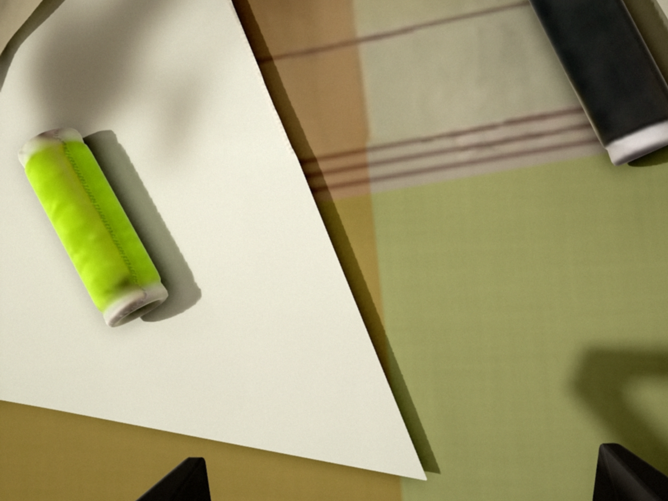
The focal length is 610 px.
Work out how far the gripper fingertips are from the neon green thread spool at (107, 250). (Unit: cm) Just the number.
12.5
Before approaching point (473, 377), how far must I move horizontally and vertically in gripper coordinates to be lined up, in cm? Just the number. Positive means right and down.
(2.7, 3.6)
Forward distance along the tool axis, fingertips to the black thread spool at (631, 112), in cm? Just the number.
8.2
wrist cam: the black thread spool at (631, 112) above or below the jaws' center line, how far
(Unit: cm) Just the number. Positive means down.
-4.6
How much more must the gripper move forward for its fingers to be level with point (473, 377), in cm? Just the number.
7.8
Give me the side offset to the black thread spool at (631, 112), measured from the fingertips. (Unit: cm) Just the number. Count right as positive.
6.4
